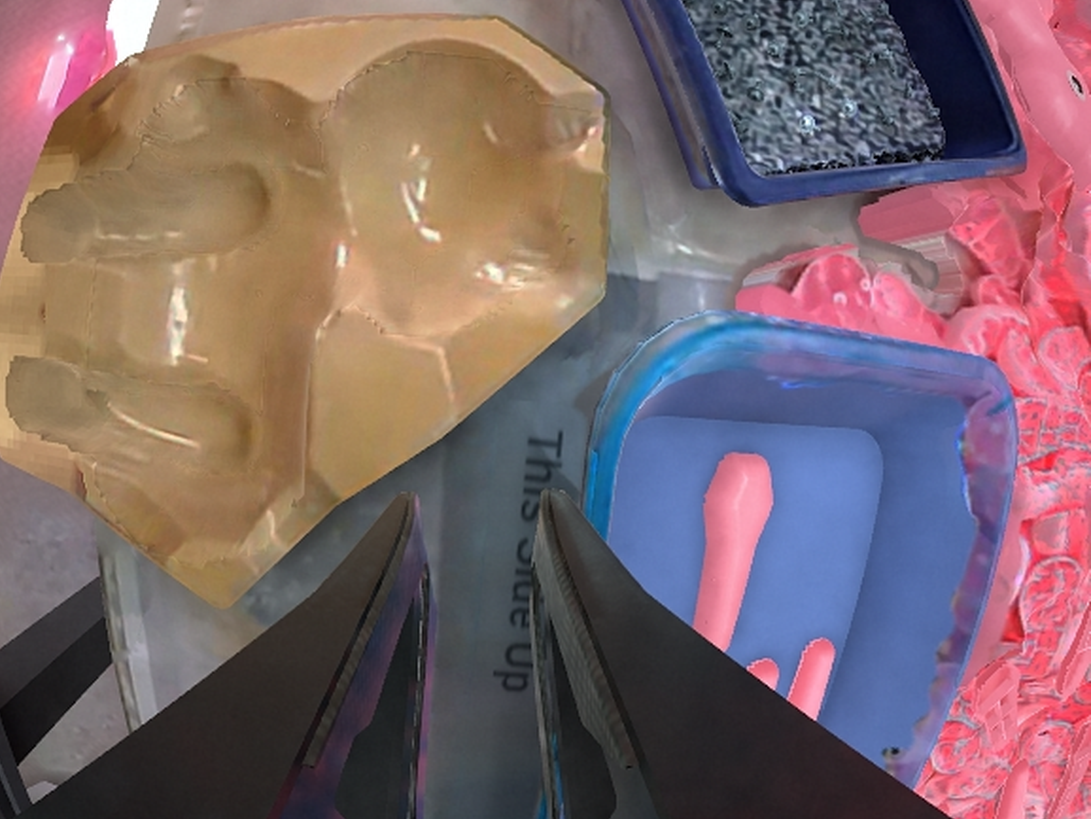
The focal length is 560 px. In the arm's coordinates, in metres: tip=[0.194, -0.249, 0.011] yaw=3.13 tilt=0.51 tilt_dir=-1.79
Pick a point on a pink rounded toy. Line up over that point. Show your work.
Pink rounded toy: pixel (1046, 72)
Spot straight below the gripper: (449, 442)
Offset right in the picture ≈ 0.272 m
Offset up in the picture ≈ 0.156 m
Picture right, in the arm's axes = (cos(yaw), sin(yaw)) = (cos(3.13), sin(3.13)) = (-1.000, 0.012)
Picture up, in the arm's axes = (-sin(yaw), cos(yaw)) = (-0.012, -1.000)
Move = offset right · picture right + offset up · picture up = 0.272 · (-1.000, 0.012) + 0.156 · (-0.012, -1.000) = (-0.274, -0.153) m
New position = tip + move = (0.194, -0.249) + (-0.274, -0.153) = (-0.080, -0.402) m
Length of the move = √((-0.274)² + (-0.153)²) = 0.314 m
Already lined up (within 0.02 m)? 0.314 ≥ 0.02, so no
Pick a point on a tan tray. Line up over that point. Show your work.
Tan tray: pixel (316, 316)
Spot straight below the gripper: (449, 442)
Offset right in the picture ≈ -0.038 m
Offset up in the picture ≈ 0.041 m
Picture right, in the arm's axes = (cos(yaw), sin(yaw)) = (cos(3.13), sin(3.13)) = (-1.000, 0.012)
Picture up, in the arm's axes = (-sin(yaw), cos(yaw)) = (-0.012, -1.000)
Move = offset right · picture right + offset up · picture up = -0.038 · (-1.000, 0.012) + 0.041 · (-0.012, -1.000) = (0.038, -0.041) m
New position = tip + move = (0.194, -0.249) + (0.038, -0.041) = (0.232, -0.290) m
Length of the move = √(0.038² + (-0.041)²) = 0.056 m
Already lined up (within 0.02 m)? 0.056 ≥ 0.02, so no
